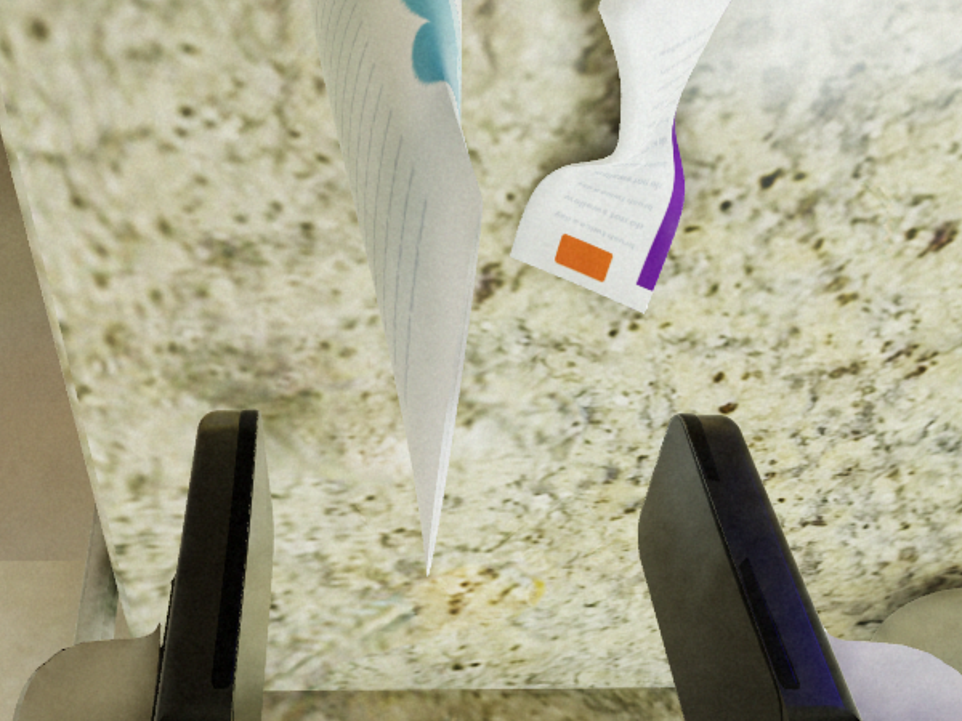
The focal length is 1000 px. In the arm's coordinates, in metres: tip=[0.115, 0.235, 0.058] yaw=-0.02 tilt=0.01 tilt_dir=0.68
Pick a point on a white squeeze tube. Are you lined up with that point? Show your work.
White squeeze tube: pixel (361, 26)
Going straight down, the gripper lands at: (451, 415)
Error right in the image ~ -0.010 m
Error up in the image ~ 0.016 m
Image right, in the arm's axes = (cos(yaw), sin(yaw)) = (cos(-0.02), sin(-0.02)) = (1.000, -0.020)
Image up, in the arm's axes = (-sin(yaw), cos(yaw)) = (0.020, 1.000)
Move = error right * image right + error up * image up = -0.010 * (1.000, -0.020) + 0.016 * (0.020, 1.000) = (-0.010, 0.016) m
Goal = tip + move = (0.115, 0.235) + (-0.010, 0.016) = (0.105, 0.251) m
Distance to move = sqrt((-0.010)**2 + 0.016**2) = 0.019 m
Lined up (within 0.02 m)? 0.019 < 0.02, so yes
